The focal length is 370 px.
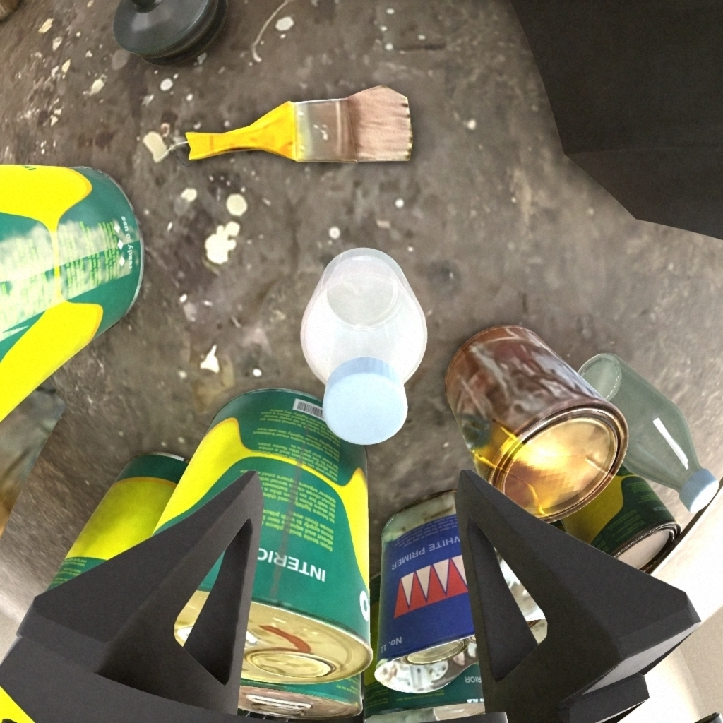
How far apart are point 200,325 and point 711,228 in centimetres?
39.5

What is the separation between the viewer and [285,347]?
0.313 metres

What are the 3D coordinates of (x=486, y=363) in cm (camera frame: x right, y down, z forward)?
(9.3, 0.1, 26.6)

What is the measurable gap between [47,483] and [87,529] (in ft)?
0.889

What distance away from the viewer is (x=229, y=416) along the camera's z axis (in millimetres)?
302

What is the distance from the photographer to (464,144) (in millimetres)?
241

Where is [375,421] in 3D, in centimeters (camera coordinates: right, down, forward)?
(0.5, 2.2, 13.4)

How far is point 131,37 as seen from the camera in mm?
152

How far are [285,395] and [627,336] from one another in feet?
1.114

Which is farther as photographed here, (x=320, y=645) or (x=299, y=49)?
(x=299, y=49)

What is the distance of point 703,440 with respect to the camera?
375mm

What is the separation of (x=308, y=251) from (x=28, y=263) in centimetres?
20.2

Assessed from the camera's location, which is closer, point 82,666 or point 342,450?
point 82,666

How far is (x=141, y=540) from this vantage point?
0.261 metres

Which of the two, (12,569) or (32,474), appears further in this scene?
(12,569)

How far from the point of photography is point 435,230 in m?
0.271

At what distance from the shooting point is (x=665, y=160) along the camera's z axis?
12.8cm
